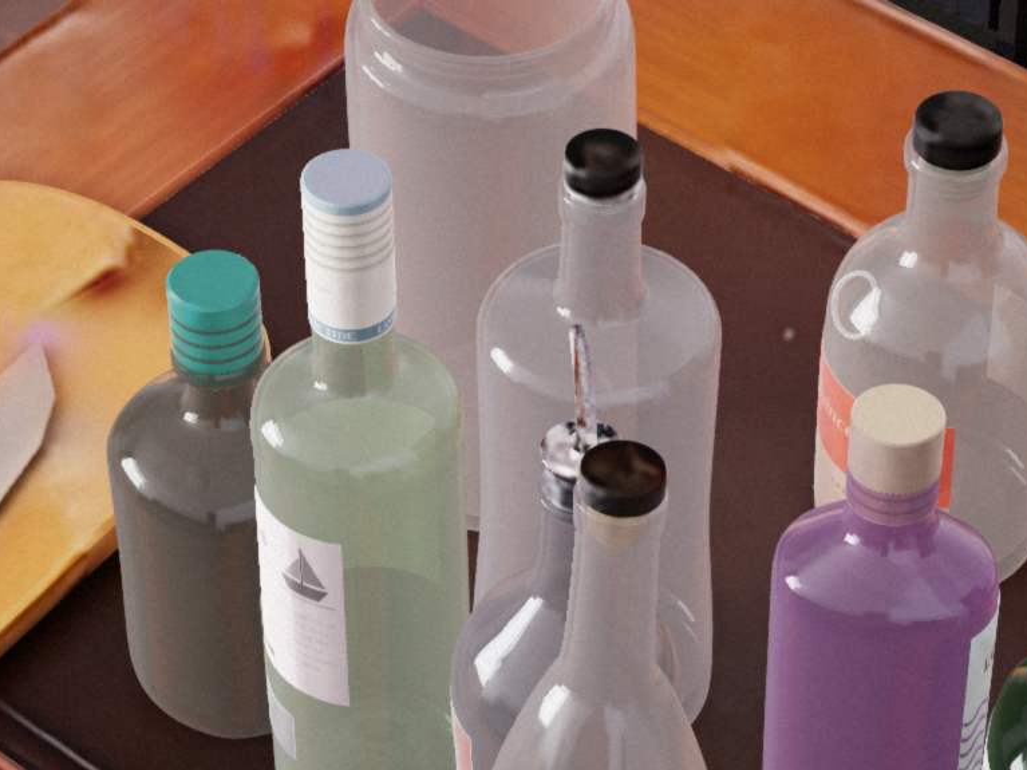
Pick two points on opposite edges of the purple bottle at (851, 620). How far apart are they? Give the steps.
Real size ≈ 8.0 cm
Opposite edges: (770, 617), (995, 627)
Apparent size = sqrt((995 - 770)^2 + (627 - 617)^2) = 225 px
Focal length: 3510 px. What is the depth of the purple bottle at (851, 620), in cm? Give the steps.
Depth = focal length * real size / apparent size = 3510 * 8.0 / 225 = 124.8 cm
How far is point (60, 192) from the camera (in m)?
1.60
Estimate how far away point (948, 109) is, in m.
1.33
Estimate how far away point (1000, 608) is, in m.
1.45
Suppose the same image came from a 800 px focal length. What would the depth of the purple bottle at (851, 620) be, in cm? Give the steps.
Depth = focal length * real size / apparent size = 800 * 8.0 / 225 = 28.4 cm
